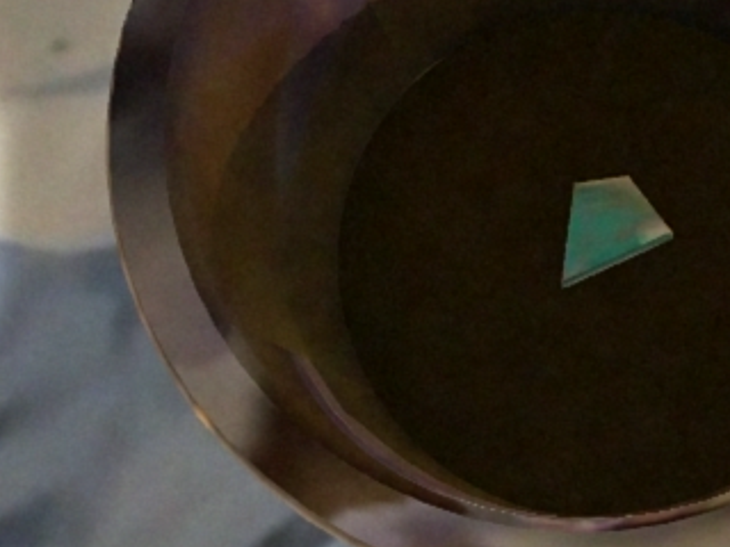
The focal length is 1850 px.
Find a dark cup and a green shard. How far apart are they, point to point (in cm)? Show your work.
Dark cup: pixel (359, 256), depth: about 25.0 cm
Green shard: pixel (617, 222), depth: about 24.1 cm
Gap in the image plane: about 3.4 cm
Depth gap = 25.0 - 24.1 = 0.9 cm
Distance = sqrt(gap in the image plane^2 + depth gap^2) = sqrt(3.4^2 + 0.9^2) = 3.5 cm
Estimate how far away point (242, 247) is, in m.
0.189
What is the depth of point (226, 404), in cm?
16.0
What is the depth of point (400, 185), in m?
0.251
